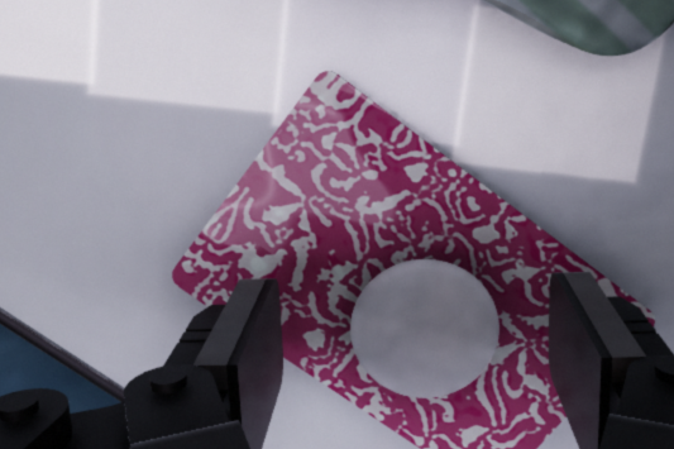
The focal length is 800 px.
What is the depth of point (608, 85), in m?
0.16
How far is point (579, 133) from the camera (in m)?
0.16
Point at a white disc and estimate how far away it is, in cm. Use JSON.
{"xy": [448, 309], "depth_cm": 15.4}
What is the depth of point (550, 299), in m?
0.15
